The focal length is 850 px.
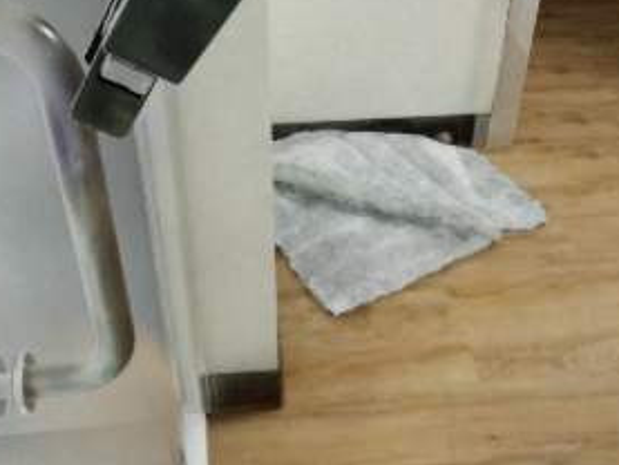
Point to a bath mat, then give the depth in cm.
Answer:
(360, 200), 202.5 cm

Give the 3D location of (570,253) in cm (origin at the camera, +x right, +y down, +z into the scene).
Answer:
(59.8, 4.9, 192.3)

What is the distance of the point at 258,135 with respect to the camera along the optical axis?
1.194m

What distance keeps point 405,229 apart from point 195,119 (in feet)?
2.952

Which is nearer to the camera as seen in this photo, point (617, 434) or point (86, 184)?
point (86, 184)

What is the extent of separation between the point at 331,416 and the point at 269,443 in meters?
0.128

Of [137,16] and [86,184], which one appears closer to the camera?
[137,16]

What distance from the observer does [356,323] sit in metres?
1.756

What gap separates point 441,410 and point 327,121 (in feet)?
2.797

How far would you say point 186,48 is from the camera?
0.863 feet

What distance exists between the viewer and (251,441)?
1.532 metres

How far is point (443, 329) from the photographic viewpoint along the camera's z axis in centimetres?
174.2

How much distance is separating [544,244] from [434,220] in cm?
26.0

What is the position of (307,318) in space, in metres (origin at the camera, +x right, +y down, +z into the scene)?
(-0.004, 0.179, 1.765)

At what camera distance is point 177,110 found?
3.788 feet

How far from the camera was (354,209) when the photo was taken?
2017 millimetres

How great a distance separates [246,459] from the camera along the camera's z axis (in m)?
1.503

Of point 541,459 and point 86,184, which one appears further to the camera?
point 541,459
